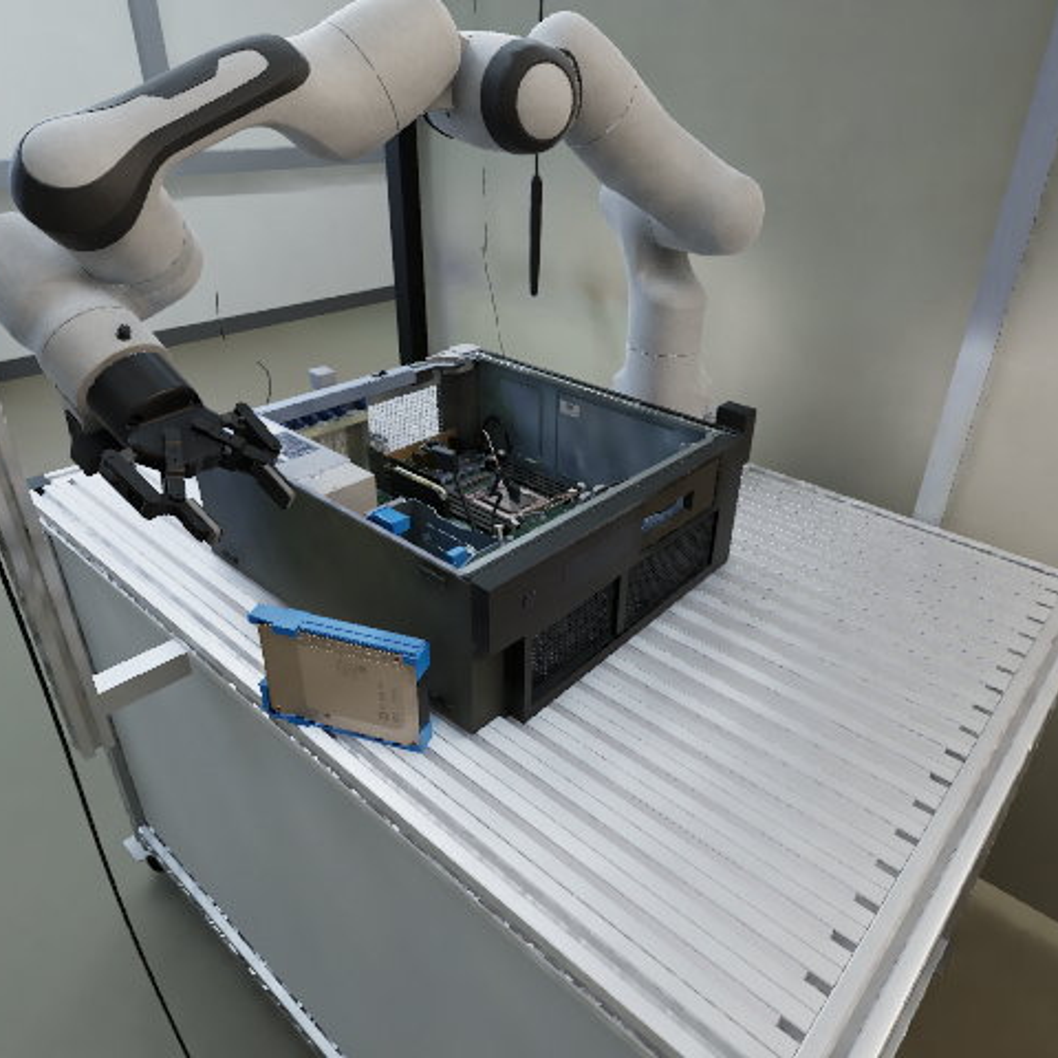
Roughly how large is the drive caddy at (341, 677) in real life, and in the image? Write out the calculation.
Actual size ≈ 15.1 cm
Edge pixels: (262, 659), (427, 697)
Apparent size = √((427 − 262)² + (697 − 659)²) = 169 px
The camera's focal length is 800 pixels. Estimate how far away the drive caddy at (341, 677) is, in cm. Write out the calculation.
Depth = focal length × actual size ÷ apparent size = 800 × 15.1 ÷ 169 = 71.5 cm
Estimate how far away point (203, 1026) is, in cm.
127.6
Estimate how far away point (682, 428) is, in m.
0.951
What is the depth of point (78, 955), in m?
1.367
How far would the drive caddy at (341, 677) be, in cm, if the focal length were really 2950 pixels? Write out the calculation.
Depth = focal length × actual size ÷ apparent size = 2950 × 15.1 ÷ 169 = 263.6 cm
